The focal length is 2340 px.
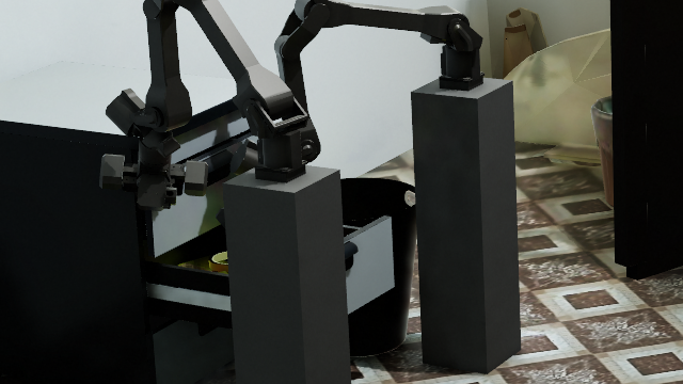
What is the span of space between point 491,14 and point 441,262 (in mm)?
1902

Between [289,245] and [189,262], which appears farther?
[189,262]

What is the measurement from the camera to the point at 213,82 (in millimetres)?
4451

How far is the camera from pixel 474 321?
172.64 inches

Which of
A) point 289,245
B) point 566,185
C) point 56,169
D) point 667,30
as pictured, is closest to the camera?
point 289,245

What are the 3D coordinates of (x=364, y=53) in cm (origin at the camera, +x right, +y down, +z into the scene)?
(5.6, -33.5, 567.3)

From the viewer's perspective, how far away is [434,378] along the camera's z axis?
440.7 cm

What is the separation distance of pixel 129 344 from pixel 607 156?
1.460 metres

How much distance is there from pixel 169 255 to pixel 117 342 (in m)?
0.249

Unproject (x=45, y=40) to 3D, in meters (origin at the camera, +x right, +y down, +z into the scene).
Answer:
(-0.588, -0.302, 4.639)

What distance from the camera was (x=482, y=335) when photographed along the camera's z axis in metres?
4.384

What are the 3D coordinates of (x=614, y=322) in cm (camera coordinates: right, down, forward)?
(54.0, 25.9, 462.6)

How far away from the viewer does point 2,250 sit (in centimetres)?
436.3

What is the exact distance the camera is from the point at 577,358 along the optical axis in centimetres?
445.3

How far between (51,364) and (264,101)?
2.865 feet

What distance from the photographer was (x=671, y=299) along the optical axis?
4733 mm

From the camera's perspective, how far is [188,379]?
4.341 metres

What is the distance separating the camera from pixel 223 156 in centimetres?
430.3

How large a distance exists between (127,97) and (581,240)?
1449 mm

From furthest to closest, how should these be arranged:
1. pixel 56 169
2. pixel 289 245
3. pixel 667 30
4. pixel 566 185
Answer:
pixel 566 185
pixel 667 30
pixel 56 169
pixel 289 245

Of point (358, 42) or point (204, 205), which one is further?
point (358, 42)

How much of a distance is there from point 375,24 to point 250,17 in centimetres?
104.9

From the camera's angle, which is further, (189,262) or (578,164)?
(578,164)
